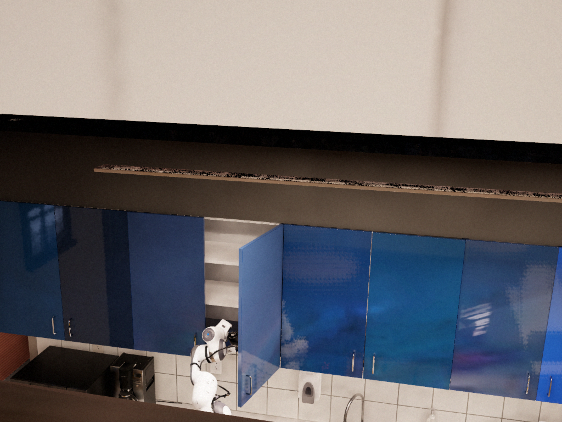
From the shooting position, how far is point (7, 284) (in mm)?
3709

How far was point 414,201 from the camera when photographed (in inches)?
122.23

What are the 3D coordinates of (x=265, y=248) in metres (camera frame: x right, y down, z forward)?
(-0.075, 0.183, 3.106)

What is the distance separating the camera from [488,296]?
10.283 ft

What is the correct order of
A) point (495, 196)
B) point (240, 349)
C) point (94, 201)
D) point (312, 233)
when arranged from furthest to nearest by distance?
point (94, 201), point (312, 233), point (240, 349), point (495, 196)

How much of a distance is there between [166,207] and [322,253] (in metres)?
0.877

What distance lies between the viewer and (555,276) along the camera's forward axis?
9.974ft

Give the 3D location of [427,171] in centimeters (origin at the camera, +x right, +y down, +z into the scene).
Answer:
(71.0, -19.3, 305.2)

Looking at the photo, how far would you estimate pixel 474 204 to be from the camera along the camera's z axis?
304.9 centimetres

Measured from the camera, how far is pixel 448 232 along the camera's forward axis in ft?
10.209

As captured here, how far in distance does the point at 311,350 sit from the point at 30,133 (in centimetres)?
193.3

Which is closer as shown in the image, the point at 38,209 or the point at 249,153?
the point at 249,153

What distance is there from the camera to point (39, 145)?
3439 millimetres

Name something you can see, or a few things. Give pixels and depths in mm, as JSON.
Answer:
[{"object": "cupboard door", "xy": [88, 303], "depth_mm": 3630}]

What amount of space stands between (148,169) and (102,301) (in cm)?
129.6

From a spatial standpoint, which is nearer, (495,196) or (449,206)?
(495,196)

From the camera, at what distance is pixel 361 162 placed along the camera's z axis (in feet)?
10.188

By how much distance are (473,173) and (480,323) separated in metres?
0.775
